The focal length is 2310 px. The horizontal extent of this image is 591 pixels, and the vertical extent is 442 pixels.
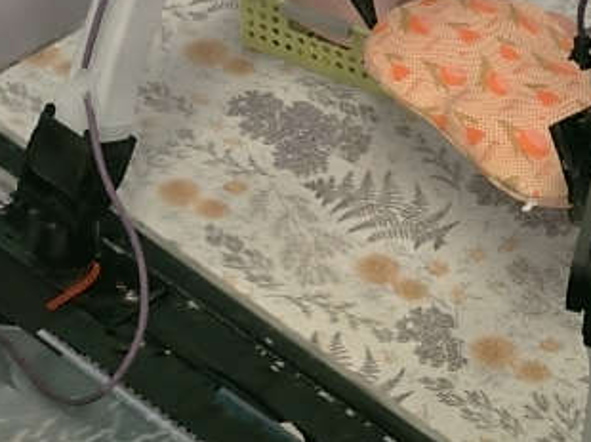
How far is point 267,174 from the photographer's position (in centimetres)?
225.8

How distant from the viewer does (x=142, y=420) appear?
6.589 ft

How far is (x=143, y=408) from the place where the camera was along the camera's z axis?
79.45 inches

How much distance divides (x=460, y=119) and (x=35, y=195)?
1.282 ft

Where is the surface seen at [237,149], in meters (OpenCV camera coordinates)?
(-0.057, -0.071, 2.285)

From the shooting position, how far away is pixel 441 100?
211.6 cm

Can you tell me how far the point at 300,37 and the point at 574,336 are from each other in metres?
0.460

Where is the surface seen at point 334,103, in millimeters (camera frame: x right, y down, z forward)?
(40, -119, 2341)

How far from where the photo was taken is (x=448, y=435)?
200.6 cm

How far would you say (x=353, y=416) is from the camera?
6.625ft

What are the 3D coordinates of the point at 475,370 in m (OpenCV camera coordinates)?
(0.161, 0.134, 2.065)

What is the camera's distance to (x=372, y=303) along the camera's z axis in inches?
83.69

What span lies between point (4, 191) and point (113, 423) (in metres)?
0.328

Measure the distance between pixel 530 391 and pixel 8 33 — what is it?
729 millimetres

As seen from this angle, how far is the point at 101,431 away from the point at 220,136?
41.2 cm

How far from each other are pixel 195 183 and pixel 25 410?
1.096 ft

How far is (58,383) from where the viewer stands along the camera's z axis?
6.688 feet

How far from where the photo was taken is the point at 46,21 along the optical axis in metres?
2.471
